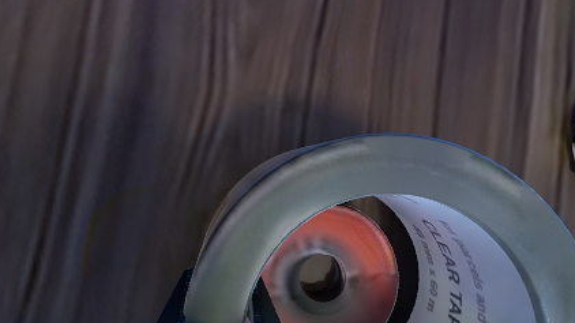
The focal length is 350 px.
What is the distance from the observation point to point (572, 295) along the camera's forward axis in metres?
0.110

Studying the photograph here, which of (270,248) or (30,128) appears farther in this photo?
(30,128)

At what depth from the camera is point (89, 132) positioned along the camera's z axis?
157 millimetres

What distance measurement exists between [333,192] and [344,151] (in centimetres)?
1.2

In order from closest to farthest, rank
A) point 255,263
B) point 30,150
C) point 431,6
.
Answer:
point 255,263
point 30,150
point 431,6

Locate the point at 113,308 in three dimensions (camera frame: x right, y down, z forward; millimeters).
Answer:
(-83, 70, 159)

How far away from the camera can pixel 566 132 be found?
205 mm

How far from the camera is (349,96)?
183mm

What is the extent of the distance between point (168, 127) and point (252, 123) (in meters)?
0.042

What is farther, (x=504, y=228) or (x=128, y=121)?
(x=128, y=121)

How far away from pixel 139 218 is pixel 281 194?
9.7 centimetres

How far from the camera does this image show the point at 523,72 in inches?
7.94

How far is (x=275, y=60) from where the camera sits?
6.92 inches

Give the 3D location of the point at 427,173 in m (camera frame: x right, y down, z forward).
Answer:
(0.037, 0.003, 0.104)

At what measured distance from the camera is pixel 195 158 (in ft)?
0.548

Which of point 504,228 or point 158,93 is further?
point 158,93

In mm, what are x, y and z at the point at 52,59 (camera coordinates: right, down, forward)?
(-116, -50, 153)

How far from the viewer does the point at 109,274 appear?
158 mm

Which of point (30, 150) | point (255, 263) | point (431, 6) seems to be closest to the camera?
point (255, 263)

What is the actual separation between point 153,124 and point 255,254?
9.8cm

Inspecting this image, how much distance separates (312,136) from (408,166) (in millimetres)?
80

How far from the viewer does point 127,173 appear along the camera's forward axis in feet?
0.526

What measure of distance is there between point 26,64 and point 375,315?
20.1cm
